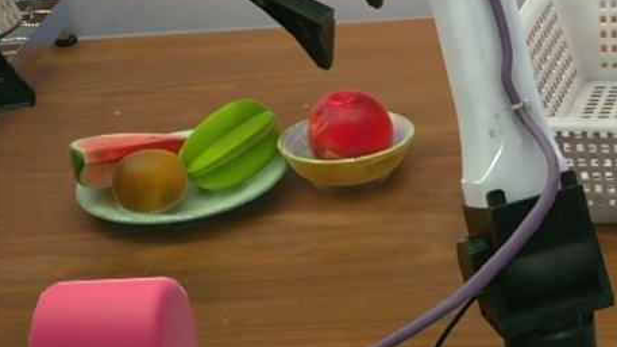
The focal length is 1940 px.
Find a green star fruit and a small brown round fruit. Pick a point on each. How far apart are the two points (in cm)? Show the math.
Green star fruit: at (226, 147), depth: about 167.4 cm
Small brown round fruit: at (132, 180), depth: about 163.3 cm
Offset in the image plane: about 7.8 cm
Depth offset = 167.4 - 163.3 = 4.1 cm
Total distance = sqrt(offset in the image plane^2 + depth offset^2) = sqrt(7.8^2 + 4.1^2) = 8.8 cm
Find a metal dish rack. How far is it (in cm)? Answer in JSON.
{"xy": [31, 11], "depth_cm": 205.8}
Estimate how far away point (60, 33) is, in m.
2.034
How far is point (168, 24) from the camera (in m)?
2.101
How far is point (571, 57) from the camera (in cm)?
181.3
